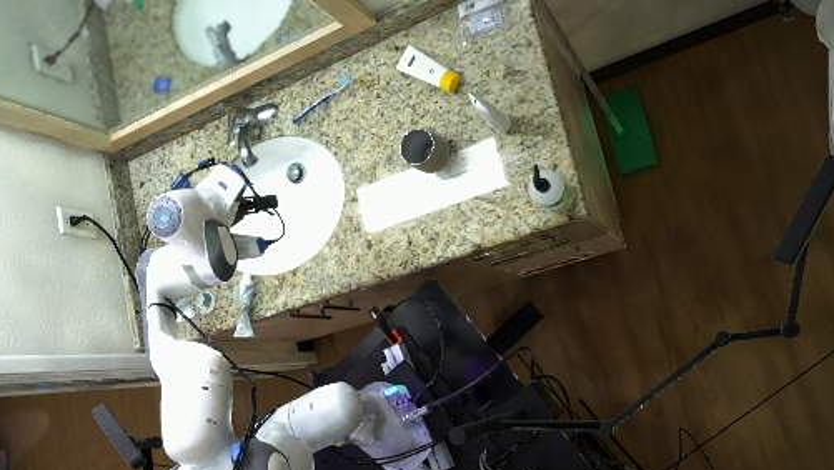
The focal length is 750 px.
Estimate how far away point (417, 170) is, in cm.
172.1
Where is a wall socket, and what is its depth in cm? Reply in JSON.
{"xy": [64, 215], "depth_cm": 189.6}
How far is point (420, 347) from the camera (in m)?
1.82
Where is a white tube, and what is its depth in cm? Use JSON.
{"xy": [410, 59], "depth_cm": 173.3}
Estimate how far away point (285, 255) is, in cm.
201.0
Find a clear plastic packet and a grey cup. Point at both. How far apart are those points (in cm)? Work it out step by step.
Clear plastic packet: at (483, 24), depth ≈ 165.8 cm
Grey cup: at (421, 150), depth ≈ 170.0 cm
Gap in the image plane ≈ 30.1 cm
Depth gap = 170.0 - 165.8 = 4.2 cm
Straight-line distance = sqrt(gap in the image plane^2 + depth gap^2) = sqrt(30.1^2 + 4.2^2) = 30.4 cm
